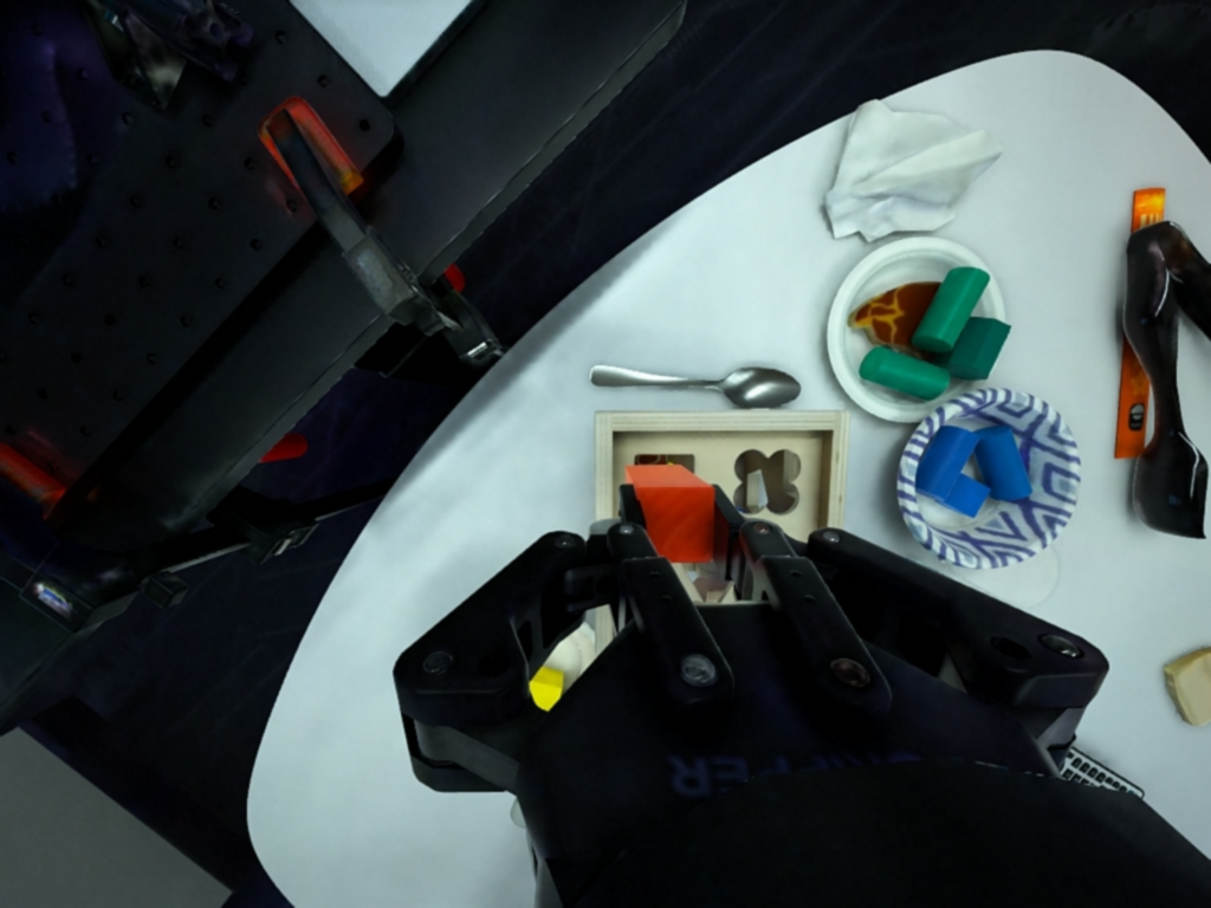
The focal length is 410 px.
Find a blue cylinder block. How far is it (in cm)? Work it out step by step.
Position in the image: (946, 464)
Edge pixels: (924, 496), (962, 428)
Apparent size = sqrt((962 - 924)**2 + (496 - 428)**2) = 78 px
Physical size ~ 6.4 cm
Depth = focal length * physical size / apparent size = 410 * 6.4 / 78 = 33.6 cm
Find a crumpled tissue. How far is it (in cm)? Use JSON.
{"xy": [937, 157], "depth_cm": 30.3}
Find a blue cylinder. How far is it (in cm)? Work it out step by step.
Position in the image: (995, 471)
Edge pixels: (987, 426), (1012, 500)
Apparent size = sqrt((1012 - 987)**2 + (500 - 426)**2) = 78 px
Physical size ~ 6.5 cm
Depth = focal length * physical size / apparent size = 410 * 6.5 / 78 = 34.2 cm
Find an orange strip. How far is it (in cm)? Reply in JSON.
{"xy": [1127, 446], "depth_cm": 37.0}
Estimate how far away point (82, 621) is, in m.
0.172
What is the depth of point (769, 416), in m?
0.220
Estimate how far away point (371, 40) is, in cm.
18.8
